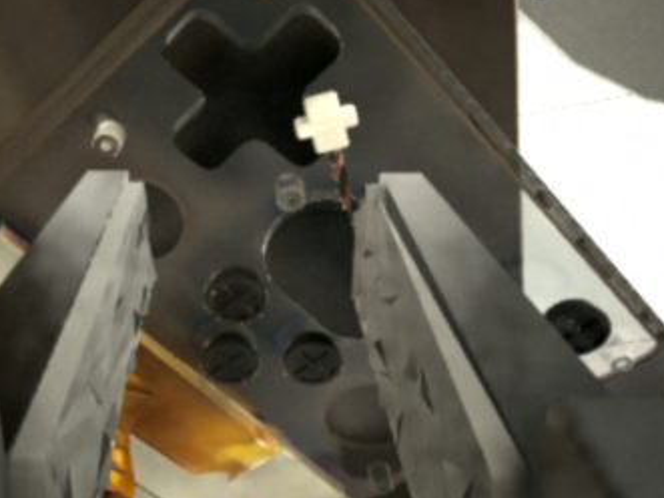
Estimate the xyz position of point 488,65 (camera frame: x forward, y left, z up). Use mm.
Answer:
(77, -17, 22)

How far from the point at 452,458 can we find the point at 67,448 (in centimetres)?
2.3

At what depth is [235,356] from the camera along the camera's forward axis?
0.092 m

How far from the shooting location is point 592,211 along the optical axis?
103.8 cm

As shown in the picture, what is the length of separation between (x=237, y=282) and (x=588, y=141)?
961mm

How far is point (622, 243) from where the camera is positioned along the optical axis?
3.543 ft

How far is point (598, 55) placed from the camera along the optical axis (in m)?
0.522

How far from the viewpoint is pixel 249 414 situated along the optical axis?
0.343ft

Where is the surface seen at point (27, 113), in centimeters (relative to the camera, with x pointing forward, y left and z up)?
(7.3, 3.7, 1.6)

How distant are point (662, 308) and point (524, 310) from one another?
3.995 ft

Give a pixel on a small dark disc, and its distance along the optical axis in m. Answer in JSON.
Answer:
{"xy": [227, 288], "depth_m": 0.085}

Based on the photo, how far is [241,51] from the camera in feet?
0.211

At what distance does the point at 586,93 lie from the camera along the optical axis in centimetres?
91.9

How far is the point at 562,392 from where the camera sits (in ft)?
0.144
